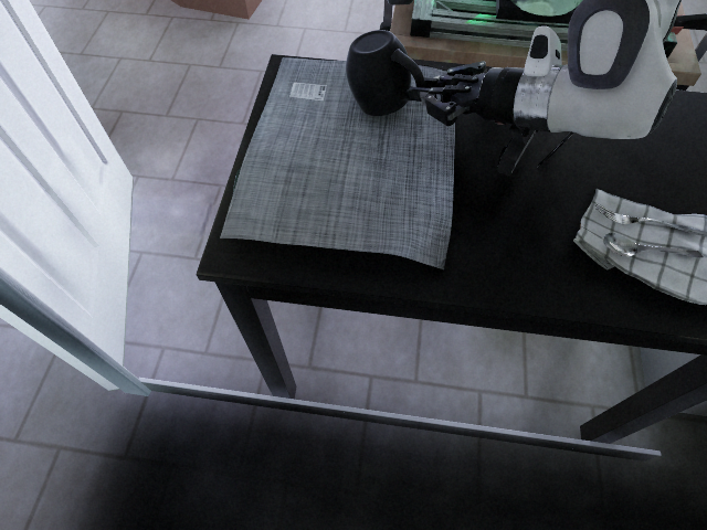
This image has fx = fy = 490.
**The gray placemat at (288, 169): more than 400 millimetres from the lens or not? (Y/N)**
Y

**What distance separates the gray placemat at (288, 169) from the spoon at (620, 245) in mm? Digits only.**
500

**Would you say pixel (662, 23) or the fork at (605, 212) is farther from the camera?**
fork at (605, 212)

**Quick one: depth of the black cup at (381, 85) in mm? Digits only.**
787

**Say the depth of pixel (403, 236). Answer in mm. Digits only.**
710

